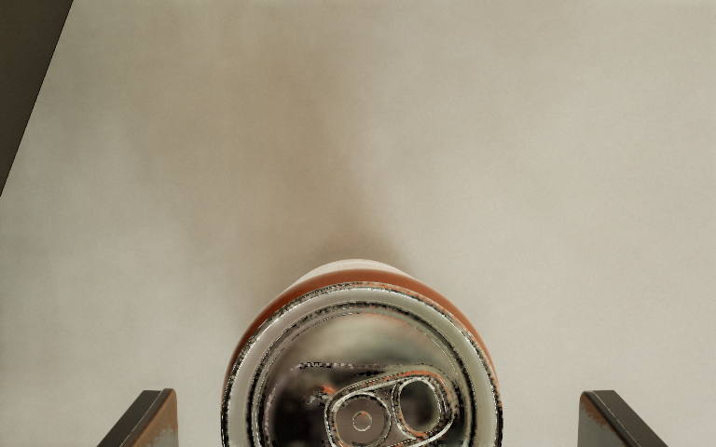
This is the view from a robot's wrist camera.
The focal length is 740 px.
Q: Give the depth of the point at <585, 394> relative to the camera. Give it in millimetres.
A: 152 mm.
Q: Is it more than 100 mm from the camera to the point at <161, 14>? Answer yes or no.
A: yes
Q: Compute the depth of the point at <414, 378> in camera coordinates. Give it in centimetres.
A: 14.1 cm from the camera.
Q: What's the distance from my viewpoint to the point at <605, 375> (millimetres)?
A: About 243 mm.
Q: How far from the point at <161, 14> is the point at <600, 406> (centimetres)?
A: Looks like 18.2 cm.
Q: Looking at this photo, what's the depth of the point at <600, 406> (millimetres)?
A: 145 mm.
